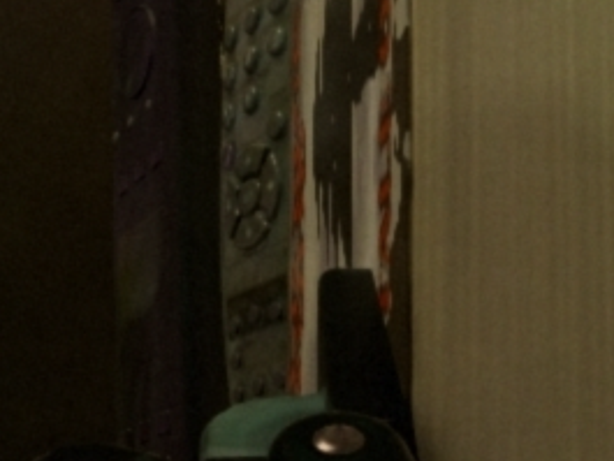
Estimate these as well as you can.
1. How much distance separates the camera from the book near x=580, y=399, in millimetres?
about 138 mm
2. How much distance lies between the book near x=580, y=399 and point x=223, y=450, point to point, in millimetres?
about 33 mm
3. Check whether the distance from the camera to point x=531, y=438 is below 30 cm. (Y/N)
Y
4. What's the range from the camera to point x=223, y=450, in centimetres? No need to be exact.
about 13 cm
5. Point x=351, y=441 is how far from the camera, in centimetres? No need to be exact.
about 12 cm
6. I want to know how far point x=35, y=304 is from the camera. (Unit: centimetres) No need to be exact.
about 56 cm
